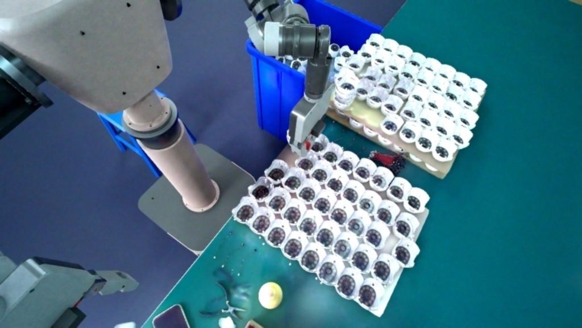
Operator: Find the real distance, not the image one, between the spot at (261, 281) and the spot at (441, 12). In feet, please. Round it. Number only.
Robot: 5
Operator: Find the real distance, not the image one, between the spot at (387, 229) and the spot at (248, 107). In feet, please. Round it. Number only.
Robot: 5
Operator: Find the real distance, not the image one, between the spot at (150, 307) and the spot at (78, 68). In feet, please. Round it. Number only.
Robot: 4
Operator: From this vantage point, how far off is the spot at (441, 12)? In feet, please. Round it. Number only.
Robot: 5
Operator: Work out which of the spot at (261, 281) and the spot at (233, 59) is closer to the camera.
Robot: spot at (261, 281)
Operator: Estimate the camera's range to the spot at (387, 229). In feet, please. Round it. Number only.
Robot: 3
